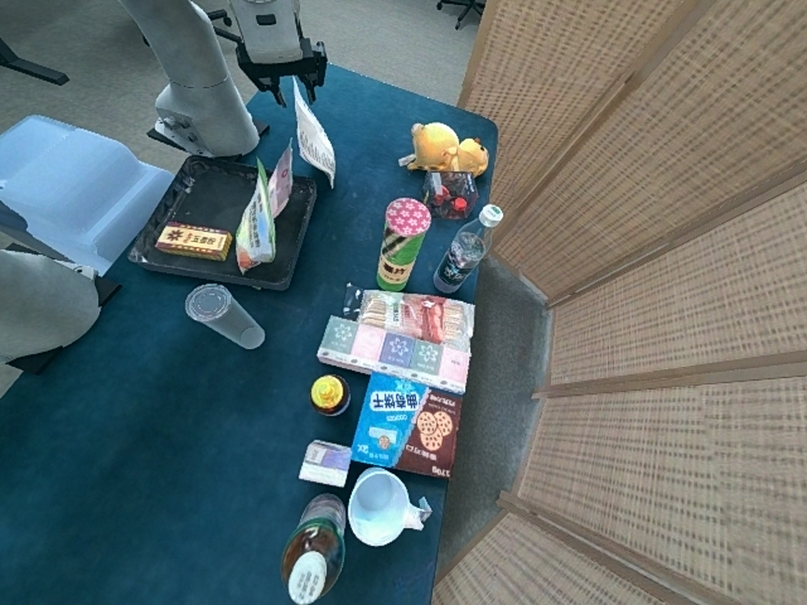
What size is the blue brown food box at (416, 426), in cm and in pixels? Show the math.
True size ~ 16.1 cm
Edges: (360, 415), (457, 434)
Apparent size = sqrt((457 - 360)**2 + (434 - 415)**2) = 99 px
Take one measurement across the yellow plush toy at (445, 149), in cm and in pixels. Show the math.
True size ~ 19.0 cm
Edges: (413, 146), (487, 153)
Apparent size = sqrt((487 - 413)**2 + (153 - 146)**2) = 74 px
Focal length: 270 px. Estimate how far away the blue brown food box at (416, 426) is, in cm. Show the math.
Depth = focal length * true size / apparent size = 270 * 16.1 / 99 = 43.9 cm
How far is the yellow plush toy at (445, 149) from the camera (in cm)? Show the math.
Depth = focal length * true size / apparent size = 270 * 19.0 / 74 = 69.3 cm
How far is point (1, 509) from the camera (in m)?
0.36
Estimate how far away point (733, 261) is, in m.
0.75
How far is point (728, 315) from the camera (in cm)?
71.2
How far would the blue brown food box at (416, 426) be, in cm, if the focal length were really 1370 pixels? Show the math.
Depth = focal length * true size / apparent size = 1370 * 16.1 / 99 = 222.8 cm
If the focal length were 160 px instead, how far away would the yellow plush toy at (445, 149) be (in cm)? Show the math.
Depth = focal length * true size / apparent size = 160 * 19.0 / 74 = 41.1 cm
